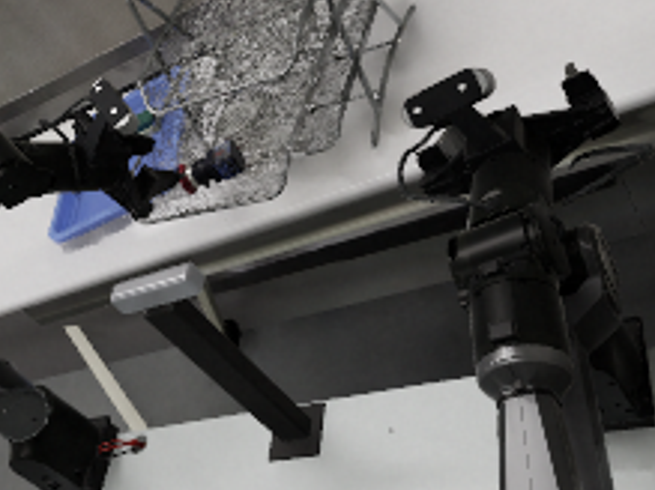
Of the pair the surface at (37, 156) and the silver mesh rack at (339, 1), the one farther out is the silver mesh rack at (339, 1).
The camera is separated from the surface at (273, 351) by 212 cm.
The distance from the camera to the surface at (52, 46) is 171 cm.
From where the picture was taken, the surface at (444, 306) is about 195 cm away.
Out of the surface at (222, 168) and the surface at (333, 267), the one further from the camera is the surface at (333, 267).
